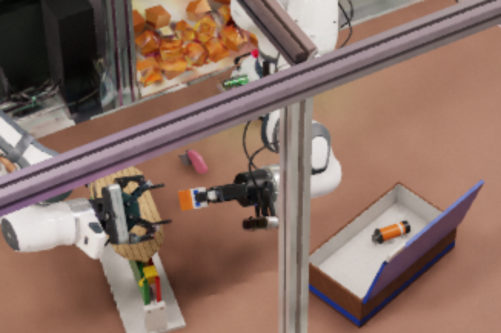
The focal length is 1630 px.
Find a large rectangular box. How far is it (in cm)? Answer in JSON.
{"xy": [357, 284], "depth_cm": 364.5}
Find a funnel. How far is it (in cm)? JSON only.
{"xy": [381, 237], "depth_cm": 370.1}
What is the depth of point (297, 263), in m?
2.793
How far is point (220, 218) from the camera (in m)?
3.840
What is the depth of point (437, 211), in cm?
371.5
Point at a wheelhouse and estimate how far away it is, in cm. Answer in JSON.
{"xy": [189, 200], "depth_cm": 339.8}
